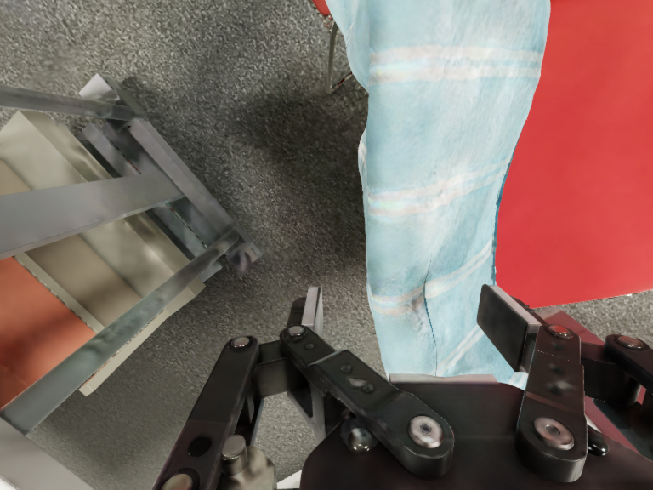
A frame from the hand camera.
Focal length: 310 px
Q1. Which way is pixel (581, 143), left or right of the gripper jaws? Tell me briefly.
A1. In this image, pixel (581, 143) sits on the gripper's right.

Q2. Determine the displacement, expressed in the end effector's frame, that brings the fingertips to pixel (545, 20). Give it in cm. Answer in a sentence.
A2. Move 7.8 cm to the right, 13.9 cm up and 5.0 cm forward.

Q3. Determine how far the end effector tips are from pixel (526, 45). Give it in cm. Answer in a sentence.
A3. The straight-line distance between the gripper tips and pixel (526, 45) is 14.3 cm.

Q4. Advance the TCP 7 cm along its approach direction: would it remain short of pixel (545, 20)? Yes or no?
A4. No

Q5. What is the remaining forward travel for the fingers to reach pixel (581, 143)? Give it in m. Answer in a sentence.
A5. Ignoring sideways offset, pixel (581, 143) is ahead of the fingertips along the approach axis by 0.321 m.

